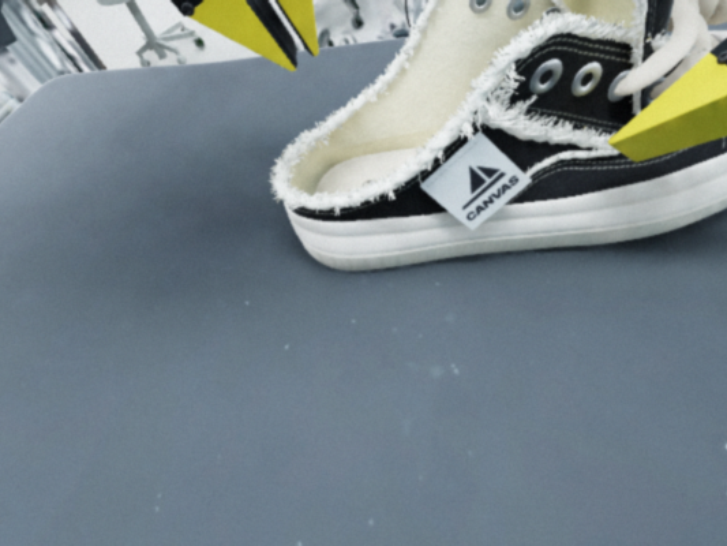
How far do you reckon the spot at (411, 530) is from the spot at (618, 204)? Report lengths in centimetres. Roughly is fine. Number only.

17

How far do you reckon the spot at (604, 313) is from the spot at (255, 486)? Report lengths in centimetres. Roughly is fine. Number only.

17

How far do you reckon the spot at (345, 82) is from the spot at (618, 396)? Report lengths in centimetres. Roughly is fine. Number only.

30

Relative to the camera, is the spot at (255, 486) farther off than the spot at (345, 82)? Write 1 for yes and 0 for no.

0

